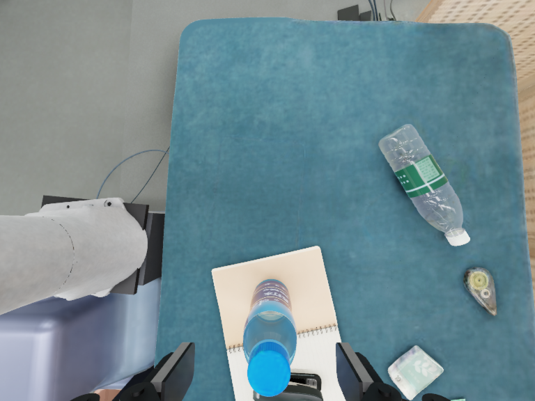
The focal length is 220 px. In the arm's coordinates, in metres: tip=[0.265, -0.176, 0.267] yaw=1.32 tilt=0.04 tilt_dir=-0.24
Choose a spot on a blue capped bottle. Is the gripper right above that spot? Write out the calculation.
Blue capped bottle: pixel (272, 313)
Spot straight below the gripper: (271, 263)
Gap right in the image ≈ 0.003 m
Gap up in the image ≈ -0.029 m
Image right, in the arm's axes = (cos(yaw), sin(yaw)) = (cos(1.32), sin(1.32)) = (0.248, 0.969)
Image up, in the arm's axes = (-sin(yaw), cos(yaw)) = (-0.969, 0.248)
Move = gap right · image right + gap up · image up = 0.003 · (0.248, 0.969) + (-0.029) · (-0.969, 0.248) = (0.029, -0.004) m
Target = tip + move = (0.265, -0.176) + (0.029, -0.004) = (0.294, -0.180) m
Distance to move = √(0.029² + (-0.004)²) = 0.029 m
Lined up (within 0.02 m)? 0.029 ≥ 0.02, so no
